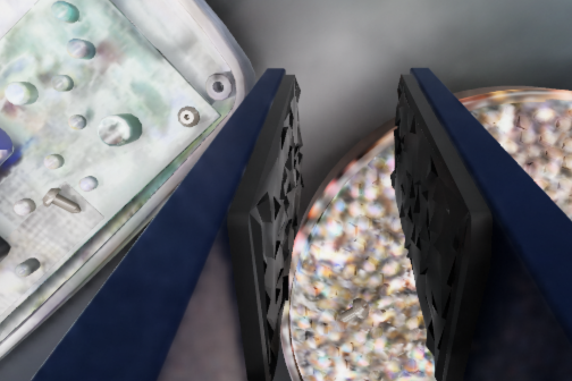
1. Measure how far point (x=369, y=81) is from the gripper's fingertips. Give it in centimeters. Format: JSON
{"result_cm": 4.6}
